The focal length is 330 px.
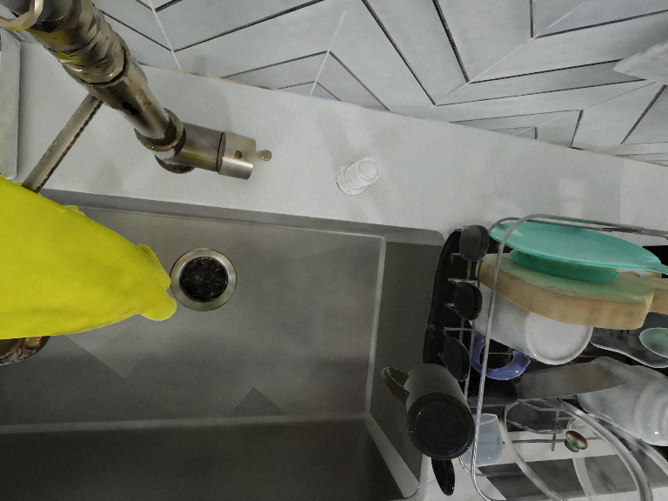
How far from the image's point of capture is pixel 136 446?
1.815 ft

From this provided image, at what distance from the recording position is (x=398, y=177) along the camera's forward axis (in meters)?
0.450

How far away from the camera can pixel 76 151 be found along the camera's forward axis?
36.2cm

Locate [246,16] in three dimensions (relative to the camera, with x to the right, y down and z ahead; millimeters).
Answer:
(-72, -192, 274)

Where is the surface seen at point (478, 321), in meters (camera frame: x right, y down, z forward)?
(0.170, 0.083, 0.391)

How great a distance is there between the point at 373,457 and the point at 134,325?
48.8 centimetres

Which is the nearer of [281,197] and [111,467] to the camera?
[281,197]

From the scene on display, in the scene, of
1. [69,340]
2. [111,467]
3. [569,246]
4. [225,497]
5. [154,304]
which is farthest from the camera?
[69,340]

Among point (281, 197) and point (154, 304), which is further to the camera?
point (281, 197)

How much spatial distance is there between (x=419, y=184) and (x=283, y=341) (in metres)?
0.407

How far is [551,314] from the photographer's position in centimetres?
28.9

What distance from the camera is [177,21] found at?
0.946 ft

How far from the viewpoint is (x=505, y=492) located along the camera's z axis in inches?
15.14

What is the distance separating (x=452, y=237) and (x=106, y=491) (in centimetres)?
59.4

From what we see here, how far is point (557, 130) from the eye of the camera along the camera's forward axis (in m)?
0.451

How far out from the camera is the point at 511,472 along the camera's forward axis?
0.409 metres

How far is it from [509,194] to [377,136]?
0.220 metres
